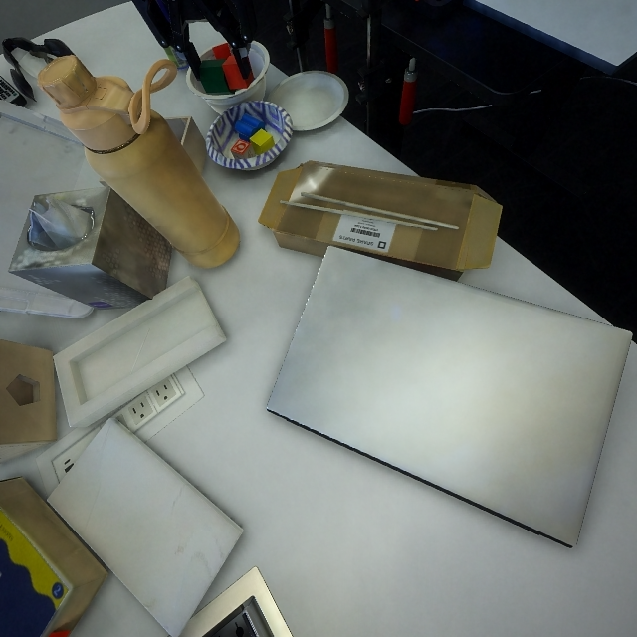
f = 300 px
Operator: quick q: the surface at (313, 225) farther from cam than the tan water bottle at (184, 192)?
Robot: yes
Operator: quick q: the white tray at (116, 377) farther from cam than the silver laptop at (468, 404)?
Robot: yes
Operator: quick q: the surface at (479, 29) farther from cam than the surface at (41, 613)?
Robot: yes
